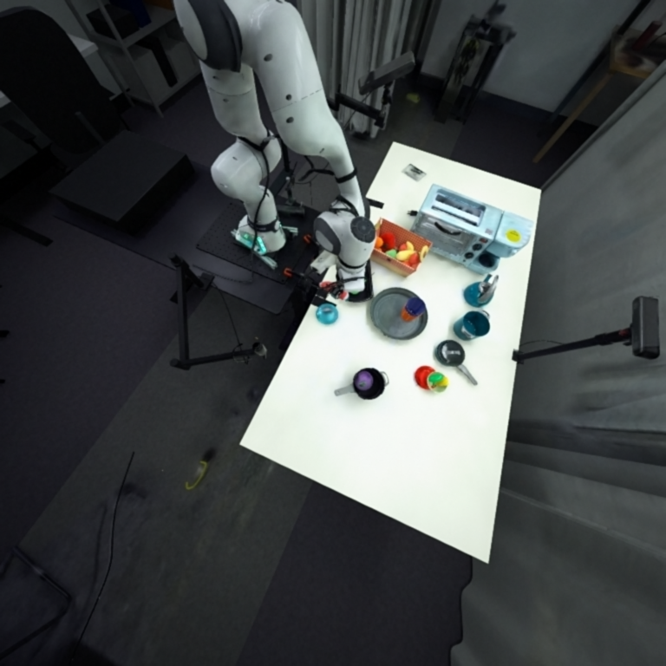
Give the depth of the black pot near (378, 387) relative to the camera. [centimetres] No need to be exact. 87
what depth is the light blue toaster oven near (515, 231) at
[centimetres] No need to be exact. 90
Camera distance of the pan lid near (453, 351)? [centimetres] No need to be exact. 89
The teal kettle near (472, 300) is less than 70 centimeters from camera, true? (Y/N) N
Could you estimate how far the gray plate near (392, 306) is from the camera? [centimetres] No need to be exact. 99
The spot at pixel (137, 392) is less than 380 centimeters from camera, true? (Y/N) Y
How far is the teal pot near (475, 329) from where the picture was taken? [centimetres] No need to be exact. 98
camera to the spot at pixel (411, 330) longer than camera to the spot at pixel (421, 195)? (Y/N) N
